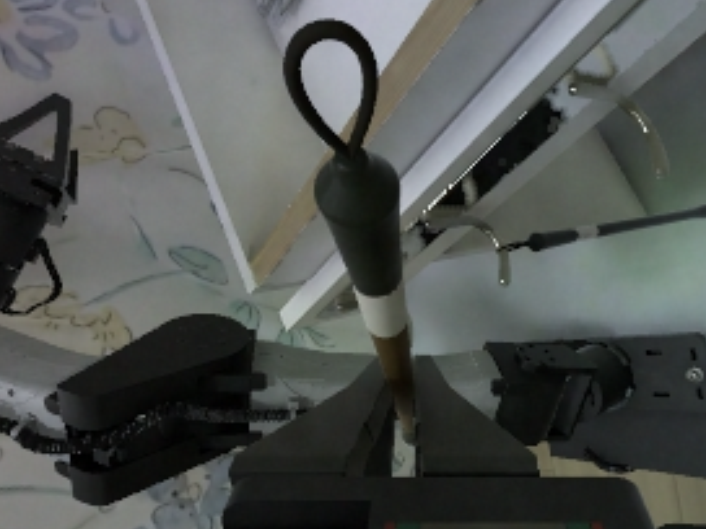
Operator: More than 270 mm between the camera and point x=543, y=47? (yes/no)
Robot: No
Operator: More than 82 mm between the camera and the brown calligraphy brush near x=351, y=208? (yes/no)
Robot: No
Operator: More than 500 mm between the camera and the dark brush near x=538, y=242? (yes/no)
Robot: No
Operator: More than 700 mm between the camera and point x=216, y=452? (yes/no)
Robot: No
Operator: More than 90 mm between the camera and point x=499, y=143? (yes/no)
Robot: Yes
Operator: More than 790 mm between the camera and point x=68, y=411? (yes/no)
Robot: No
